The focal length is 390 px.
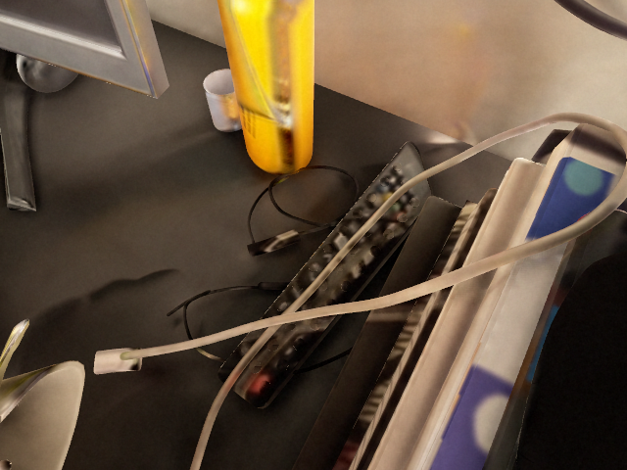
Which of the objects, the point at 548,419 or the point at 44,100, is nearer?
the point at 548,419

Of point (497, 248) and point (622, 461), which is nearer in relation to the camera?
point (622, 461)

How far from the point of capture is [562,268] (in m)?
0.12

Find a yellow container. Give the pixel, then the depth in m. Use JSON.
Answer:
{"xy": [271, 104], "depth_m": 0.202}

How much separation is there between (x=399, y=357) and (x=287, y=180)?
0.14 m

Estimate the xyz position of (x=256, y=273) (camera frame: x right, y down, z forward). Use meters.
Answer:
(-0.034, 0.023, 0.236)

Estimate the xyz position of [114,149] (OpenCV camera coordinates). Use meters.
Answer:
(-0.142, -0.061, 0.281)

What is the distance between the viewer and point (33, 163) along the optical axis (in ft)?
0.91

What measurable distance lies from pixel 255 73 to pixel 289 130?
0.04m

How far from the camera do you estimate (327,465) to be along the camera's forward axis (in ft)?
0.50

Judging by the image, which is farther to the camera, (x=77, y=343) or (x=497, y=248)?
(x=77, y=343)

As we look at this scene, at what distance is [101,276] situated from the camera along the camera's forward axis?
239mm

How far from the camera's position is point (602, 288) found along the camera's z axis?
0.329ft

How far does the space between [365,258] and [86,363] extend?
16.4 centimetres

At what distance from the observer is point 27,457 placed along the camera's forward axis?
113mm

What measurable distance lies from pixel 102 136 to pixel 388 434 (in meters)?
0.28

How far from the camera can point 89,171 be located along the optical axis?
27.3 centimetres

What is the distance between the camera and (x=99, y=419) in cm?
20.5
